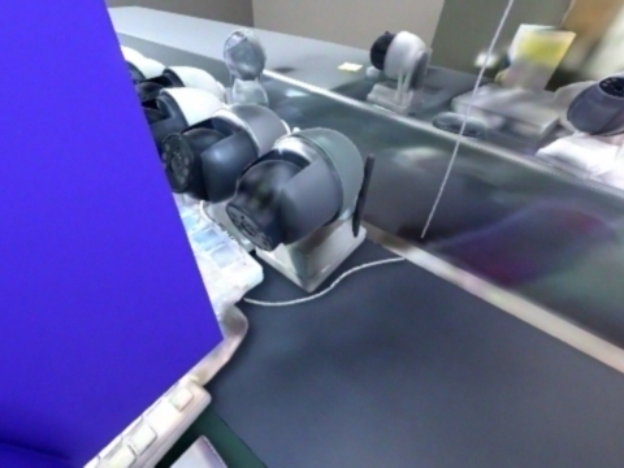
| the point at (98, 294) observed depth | 11.8 cm |
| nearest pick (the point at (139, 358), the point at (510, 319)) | the point at (139, 358) |
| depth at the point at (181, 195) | 43.6 cm |
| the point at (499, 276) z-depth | 42.1 cm |
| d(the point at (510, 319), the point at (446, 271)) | 9.4 cm |
